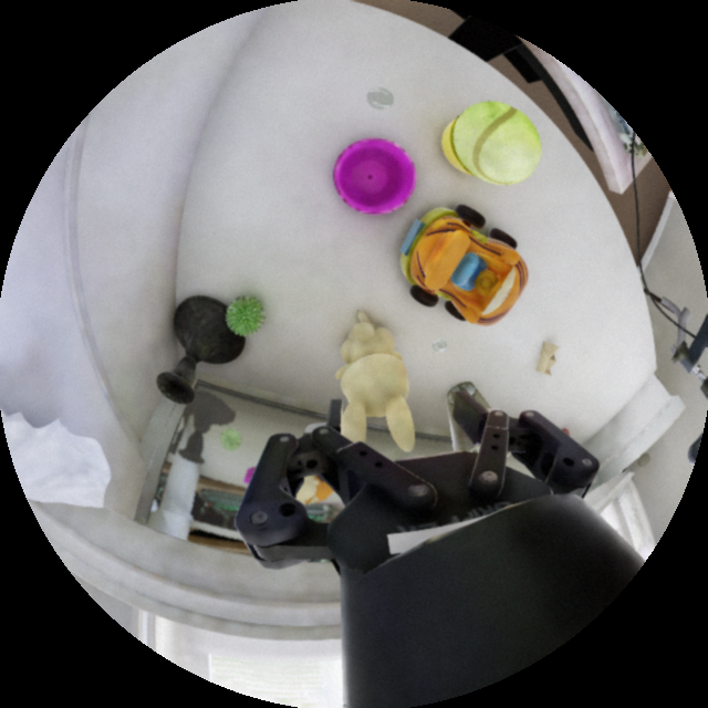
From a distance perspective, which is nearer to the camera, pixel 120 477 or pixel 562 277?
pixel 120 477

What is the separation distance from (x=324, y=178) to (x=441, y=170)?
0.10m

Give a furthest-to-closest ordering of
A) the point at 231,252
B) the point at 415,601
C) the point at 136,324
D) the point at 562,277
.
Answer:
1. the point at 562,277
2. the point at 231,252
3. the point at 136,324
4. the point at 415,601

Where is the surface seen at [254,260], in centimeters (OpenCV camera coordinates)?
(-9.2, -8.7, 20.6)

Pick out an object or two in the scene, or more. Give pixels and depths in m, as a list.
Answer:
- purple bowl (366, 186): 0.169 m
- yellow bunny toy (373, 363): 0.203 m
- green spiky ball (249, 315): 0.212 m
- orange toy car (476, 284): 0.182 m
- black round-based holder (190, 326): 0.224 m
- white crumpled tissue (100, 468): 0.059 m

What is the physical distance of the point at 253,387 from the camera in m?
0.31

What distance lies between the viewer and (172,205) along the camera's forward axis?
141 millimetres

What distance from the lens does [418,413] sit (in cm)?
37.0

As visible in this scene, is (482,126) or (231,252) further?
(231,252)

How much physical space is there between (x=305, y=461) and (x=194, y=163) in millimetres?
248

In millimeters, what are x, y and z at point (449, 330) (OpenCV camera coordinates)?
(111, -28, 271)

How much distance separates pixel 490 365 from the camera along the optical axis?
1.029 ft

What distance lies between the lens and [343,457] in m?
0.09

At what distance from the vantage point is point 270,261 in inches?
8.22

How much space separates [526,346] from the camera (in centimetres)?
29.5

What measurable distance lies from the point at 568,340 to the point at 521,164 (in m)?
0.33

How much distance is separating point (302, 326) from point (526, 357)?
0.32 m

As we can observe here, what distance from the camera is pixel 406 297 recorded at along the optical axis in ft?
0.79
